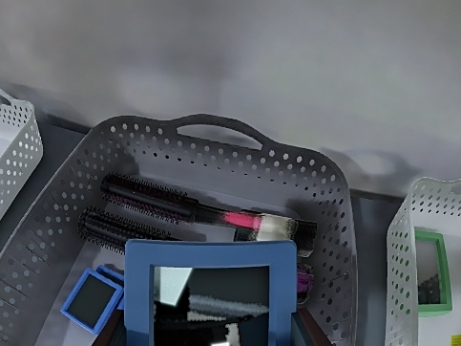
In my own camera frame, to point at the hair brush seen at [141, 193] I have to go up.
The straight-line distance between the gripper tips and the blue mirror seen at [89, 289] is 6.1 inches.
The white basket seen at [14, 169] lies to the gripper's left.
To be in line with the hair brush seen at [141, 193], the fingertips should slide 2.7 inches left.
